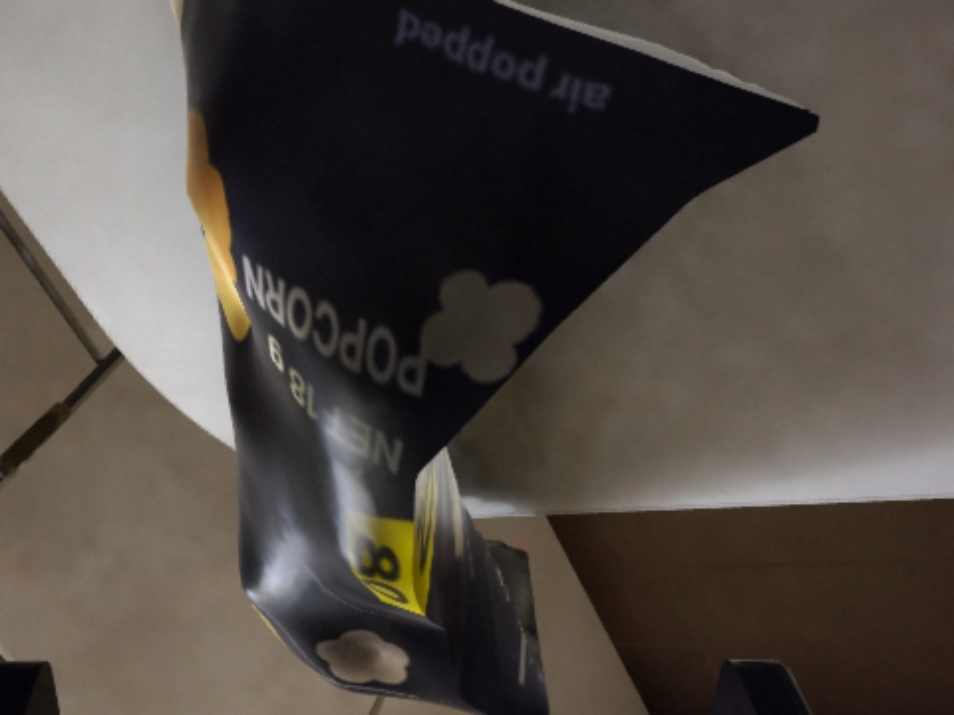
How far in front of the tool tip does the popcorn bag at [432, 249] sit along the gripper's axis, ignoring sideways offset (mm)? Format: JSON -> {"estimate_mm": 13}
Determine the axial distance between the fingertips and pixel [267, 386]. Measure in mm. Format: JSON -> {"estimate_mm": 40}
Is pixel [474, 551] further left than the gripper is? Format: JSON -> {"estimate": false}
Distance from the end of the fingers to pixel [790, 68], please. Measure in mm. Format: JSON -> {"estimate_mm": 107}
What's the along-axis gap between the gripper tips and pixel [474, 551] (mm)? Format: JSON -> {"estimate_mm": 69}
